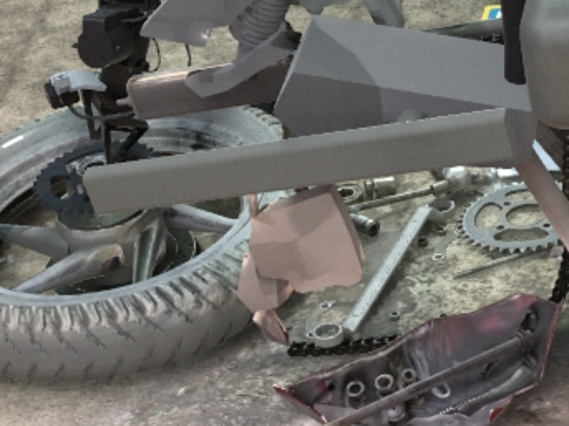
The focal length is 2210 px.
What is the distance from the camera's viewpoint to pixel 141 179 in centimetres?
266.5

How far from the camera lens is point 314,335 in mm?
2951

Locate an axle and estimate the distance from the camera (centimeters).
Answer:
[525, 340], 283.4 centimeters

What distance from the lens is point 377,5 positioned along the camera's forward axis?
2.779 meters

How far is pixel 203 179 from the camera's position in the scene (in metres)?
2.647

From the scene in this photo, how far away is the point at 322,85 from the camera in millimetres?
2604

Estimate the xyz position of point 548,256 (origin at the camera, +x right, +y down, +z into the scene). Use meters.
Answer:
(0.365, 0.060, 3.080)

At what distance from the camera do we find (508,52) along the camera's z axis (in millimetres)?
2594

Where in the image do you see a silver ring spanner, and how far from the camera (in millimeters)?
(344, 330), 2969 millimeters

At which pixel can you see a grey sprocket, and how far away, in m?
(485, 237), 3.122 m

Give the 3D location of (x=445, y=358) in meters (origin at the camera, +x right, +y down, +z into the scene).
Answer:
(0.208, 0.189, 2.874)

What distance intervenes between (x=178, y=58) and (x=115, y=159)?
2.294ft

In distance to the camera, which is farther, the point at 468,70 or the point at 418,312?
the point at 418,312

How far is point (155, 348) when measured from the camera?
2966 millimetres

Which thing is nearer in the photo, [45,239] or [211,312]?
[211,312]

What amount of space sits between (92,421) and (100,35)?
519mm

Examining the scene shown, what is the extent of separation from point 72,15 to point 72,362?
1.160 metres

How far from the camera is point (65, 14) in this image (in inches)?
157.13

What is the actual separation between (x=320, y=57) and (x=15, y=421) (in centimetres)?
70.9

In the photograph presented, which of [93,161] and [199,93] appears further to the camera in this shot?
[93,161]
